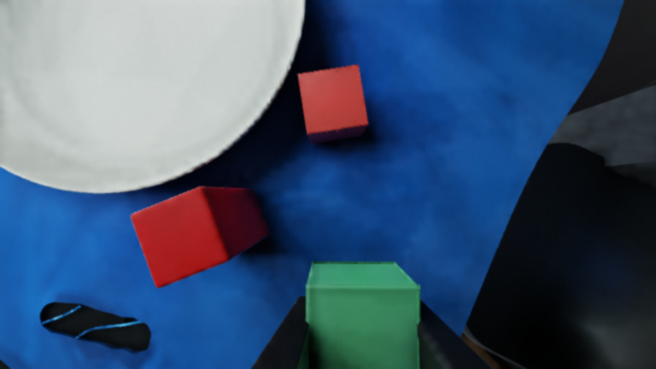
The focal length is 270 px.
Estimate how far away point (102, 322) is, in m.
0.156
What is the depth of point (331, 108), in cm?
13.1
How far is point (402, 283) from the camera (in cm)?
7.9
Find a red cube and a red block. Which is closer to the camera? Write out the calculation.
Red cube: at (328, 119), depth ≈ 13.1 cm
Red block: at (185, 225), depth ≈ 9.8 cm
Compare the depths: 9.8 < 13.1
Answer: red block
